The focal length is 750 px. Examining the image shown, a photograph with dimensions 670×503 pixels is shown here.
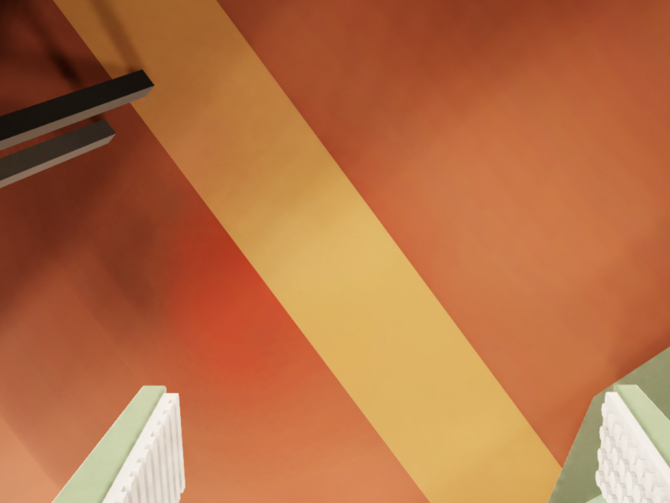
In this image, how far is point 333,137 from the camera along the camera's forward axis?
1163mm

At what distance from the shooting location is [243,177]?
1.299 metres

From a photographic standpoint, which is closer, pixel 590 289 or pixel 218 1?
pixel 590 289

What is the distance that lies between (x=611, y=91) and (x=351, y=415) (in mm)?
784

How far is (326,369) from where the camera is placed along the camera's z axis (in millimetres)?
1401

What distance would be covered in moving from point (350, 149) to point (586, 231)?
1.231 ft

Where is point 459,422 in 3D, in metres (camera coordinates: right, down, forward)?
(0.213, 0.293, 1.282)

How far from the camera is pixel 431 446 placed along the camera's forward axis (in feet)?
4.403

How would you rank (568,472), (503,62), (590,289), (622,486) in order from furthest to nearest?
(590,289), (503,62), (568,472), (622,486)

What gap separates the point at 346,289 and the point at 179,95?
44.2cm

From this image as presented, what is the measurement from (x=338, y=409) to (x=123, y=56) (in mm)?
755

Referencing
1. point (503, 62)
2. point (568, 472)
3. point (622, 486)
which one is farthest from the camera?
point (503, 62)

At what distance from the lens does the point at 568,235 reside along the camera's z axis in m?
1.024

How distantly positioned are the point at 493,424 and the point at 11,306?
1.272m

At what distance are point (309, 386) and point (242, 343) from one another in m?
0.164

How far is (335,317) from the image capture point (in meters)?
1.328

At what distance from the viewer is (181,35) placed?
1235 millimetres

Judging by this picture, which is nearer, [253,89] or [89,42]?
[253,89]

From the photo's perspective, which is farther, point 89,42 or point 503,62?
point 89,42

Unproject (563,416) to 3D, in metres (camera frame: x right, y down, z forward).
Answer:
(0.357, 0.257, 1.162)

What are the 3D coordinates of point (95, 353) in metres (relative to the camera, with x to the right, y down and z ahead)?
(-0.566, 0.241, 1.799)

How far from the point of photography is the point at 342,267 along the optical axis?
127.0cm

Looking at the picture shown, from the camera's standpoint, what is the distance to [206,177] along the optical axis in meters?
1.348
